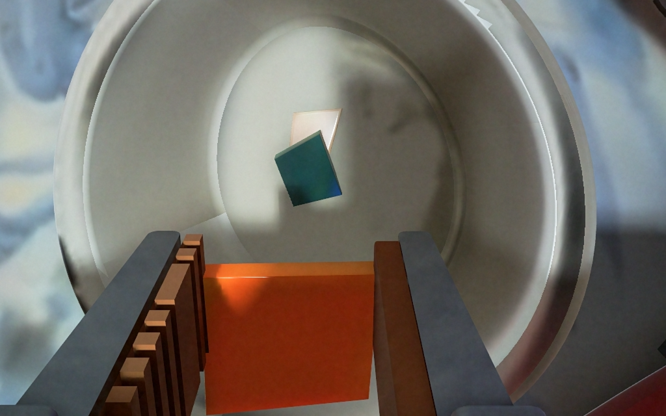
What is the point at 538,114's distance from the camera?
0.337 ft

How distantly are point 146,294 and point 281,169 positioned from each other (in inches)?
3.99

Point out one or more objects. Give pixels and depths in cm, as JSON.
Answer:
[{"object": "loose teal tile", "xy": [314, 160], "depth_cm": 16.8}, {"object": "loose orange tile", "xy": [310, 325], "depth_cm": 8.6}]

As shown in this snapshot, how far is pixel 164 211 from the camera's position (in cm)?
14.4

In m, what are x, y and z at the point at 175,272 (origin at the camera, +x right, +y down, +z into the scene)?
(-0.017, 0.007, 0.074)

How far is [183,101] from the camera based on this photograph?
0.148 metres

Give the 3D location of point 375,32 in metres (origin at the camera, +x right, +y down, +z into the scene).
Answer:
(0.010, -0.043, 0.165)

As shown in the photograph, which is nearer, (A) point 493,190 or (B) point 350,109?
(A) point 493,190

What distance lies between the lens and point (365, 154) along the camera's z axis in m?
0.172

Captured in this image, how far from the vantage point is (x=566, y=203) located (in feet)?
0.340

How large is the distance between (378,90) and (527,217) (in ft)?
0.214

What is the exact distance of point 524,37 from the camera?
0.339 ft

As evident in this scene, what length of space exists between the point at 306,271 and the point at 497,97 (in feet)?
0.181

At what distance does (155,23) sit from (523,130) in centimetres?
6.5

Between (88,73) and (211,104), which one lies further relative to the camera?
(211,104)

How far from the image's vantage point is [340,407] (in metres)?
0.119

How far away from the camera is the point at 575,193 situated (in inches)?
4.09
